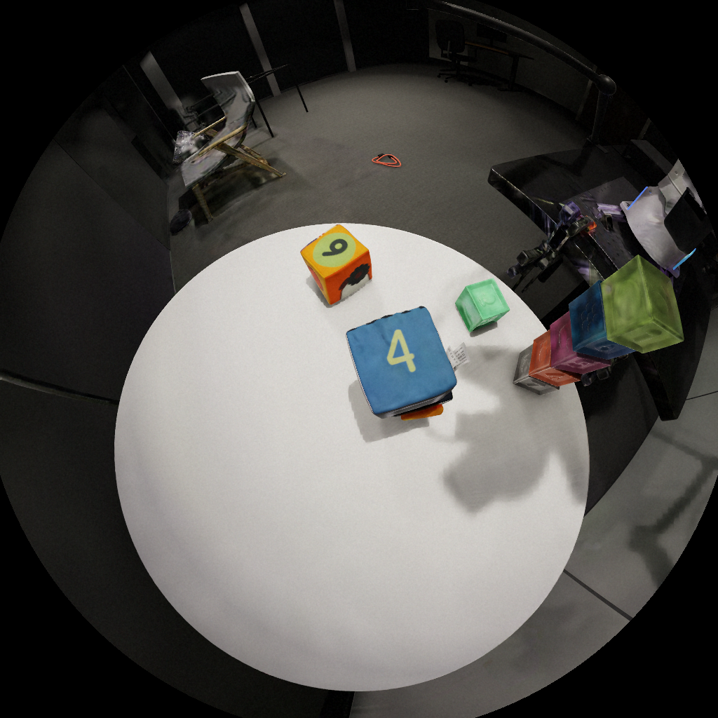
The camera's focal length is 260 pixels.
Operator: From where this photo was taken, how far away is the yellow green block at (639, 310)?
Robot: 4.1 inches
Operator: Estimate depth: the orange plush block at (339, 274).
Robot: 13.7 inches
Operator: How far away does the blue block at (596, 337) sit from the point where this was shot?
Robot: 6.0 inches
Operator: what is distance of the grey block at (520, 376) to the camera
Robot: 12.9 inches
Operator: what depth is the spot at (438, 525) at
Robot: 12.0 inches
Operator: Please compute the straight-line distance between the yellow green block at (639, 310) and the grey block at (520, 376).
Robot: 9.3 inches
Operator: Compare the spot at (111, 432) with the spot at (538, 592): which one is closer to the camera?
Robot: the spot at (538, 592)
